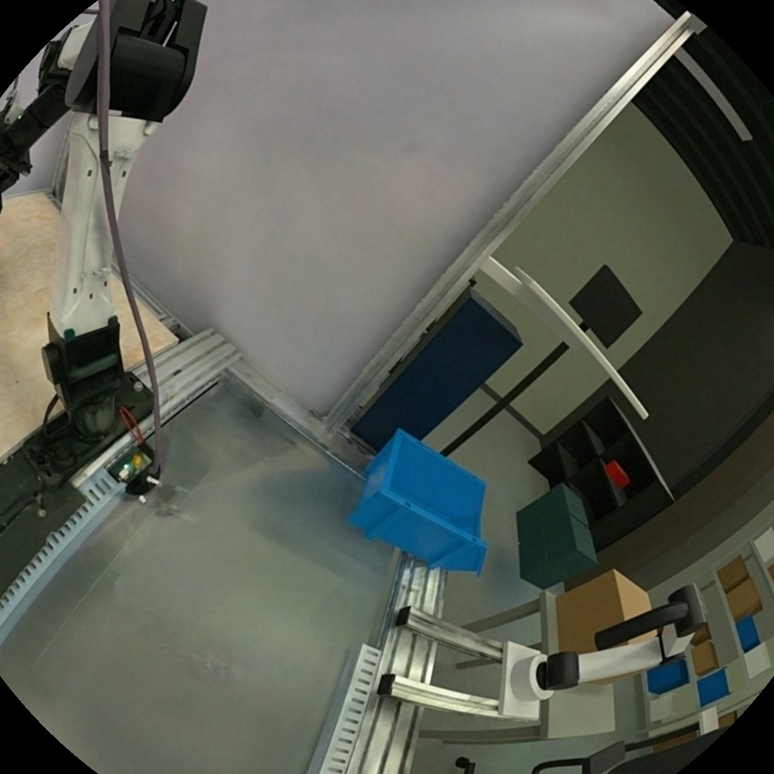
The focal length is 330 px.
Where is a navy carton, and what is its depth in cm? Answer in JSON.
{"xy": [485, 344], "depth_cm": 48.6}
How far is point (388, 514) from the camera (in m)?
0.443
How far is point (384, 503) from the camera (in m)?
0.438
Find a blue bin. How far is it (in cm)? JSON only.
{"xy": [400, 500], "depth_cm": 42.2}
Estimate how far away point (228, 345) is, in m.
0.568
